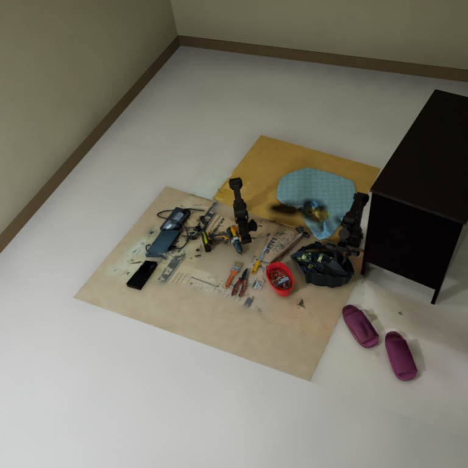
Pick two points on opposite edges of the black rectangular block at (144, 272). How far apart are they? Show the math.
Physical span ≈ 22.3 cm
Endpoints: (132, 288), (154, 261)
Span in pixels = sqrt((154 - 132)^2 + (288 - 261)^2) = 35 px
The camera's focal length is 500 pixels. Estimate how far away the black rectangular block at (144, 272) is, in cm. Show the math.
Distance from the camera = focal length * physical span / span in pixels = 500 * 22.3 / 35 = 318.6 cm
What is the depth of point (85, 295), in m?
3.208
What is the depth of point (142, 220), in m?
3.569
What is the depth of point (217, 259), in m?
3.265
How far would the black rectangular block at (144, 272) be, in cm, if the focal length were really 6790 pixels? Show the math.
Distance from the camera = focal length * physical span / span in pixels = 6790 * 22.3 / 35 = 4326.2 cm
